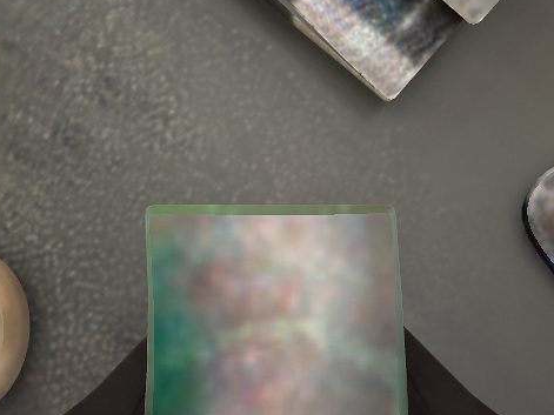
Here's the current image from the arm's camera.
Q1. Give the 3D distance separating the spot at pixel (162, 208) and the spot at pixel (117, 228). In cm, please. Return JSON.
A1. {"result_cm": 18}

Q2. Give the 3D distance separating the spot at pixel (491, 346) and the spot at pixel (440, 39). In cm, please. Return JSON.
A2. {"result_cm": 13}

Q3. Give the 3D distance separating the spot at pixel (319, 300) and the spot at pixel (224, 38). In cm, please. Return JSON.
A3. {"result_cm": 21}

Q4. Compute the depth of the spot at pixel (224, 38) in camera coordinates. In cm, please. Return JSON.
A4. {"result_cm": 25}

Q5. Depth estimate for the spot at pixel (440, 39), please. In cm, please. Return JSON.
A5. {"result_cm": 23}

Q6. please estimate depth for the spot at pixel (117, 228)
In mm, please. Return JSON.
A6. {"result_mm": 244}

